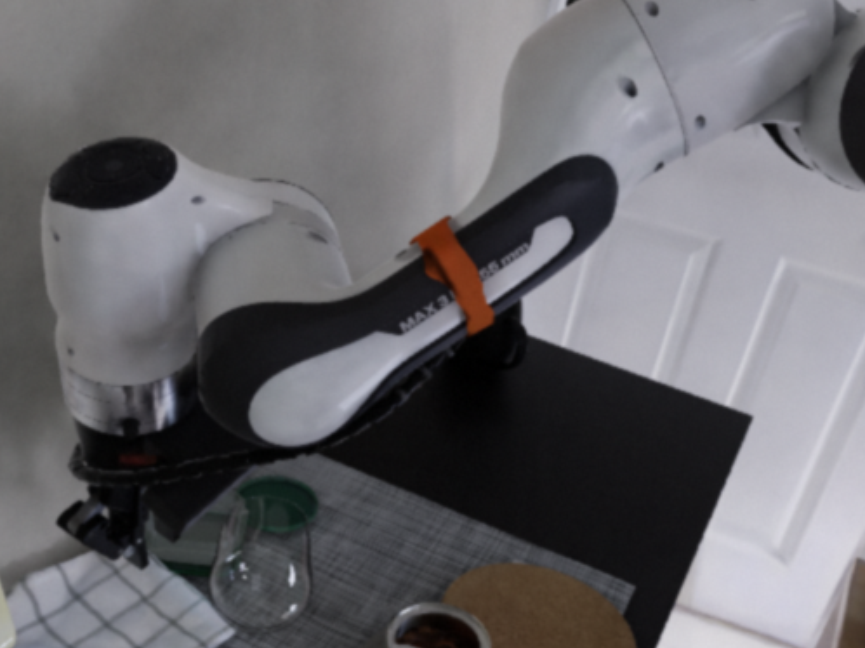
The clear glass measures 83 mm across.
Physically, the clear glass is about 117 mm in length.
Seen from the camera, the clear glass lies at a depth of 847 mm.
